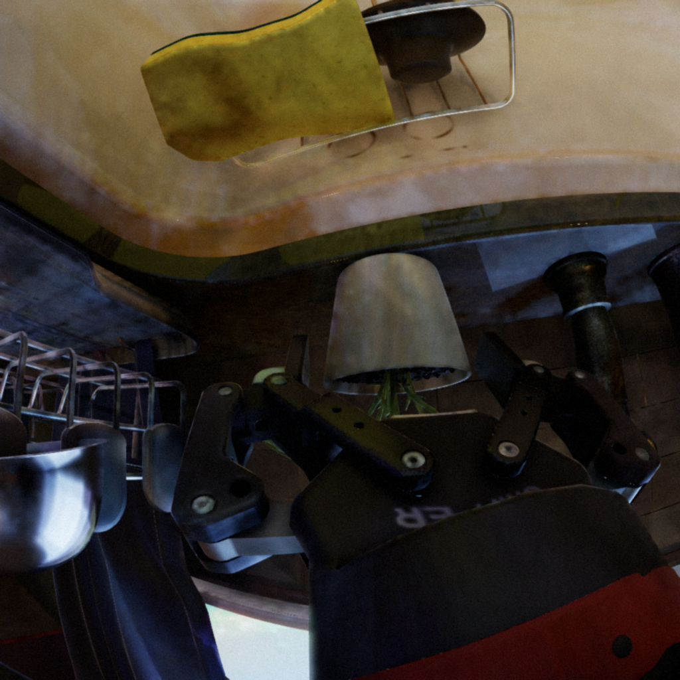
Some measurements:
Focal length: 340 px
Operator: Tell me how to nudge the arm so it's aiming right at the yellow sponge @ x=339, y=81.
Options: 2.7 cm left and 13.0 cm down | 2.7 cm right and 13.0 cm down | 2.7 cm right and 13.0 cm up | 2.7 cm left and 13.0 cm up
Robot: 2.7 cm left and 13.0 cm up
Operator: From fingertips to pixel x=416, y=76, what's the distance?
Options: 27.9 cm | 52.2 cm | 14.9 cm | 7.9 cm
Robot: 14.9 cm
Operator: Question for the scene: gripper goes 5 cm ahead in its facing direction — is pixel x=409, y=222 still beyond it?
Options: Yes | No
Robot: No
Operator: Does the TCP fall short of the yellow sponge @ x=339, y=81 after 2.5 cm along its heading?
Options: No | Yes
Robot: No
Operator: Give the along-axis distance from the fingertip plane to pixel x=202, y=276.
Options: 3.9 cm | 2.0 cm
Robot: 3.9 cm
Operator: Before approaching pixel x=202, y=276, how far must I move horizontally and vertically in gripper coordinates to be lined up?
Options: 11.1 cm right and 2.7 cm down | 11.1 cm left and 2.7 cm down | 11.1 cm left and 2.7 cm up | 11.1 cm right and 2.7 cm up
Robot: 11.1 cm left and 2.7 cm up
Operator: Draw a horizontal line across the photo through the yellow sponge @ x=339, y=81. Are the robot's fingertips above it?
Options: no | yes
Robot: no
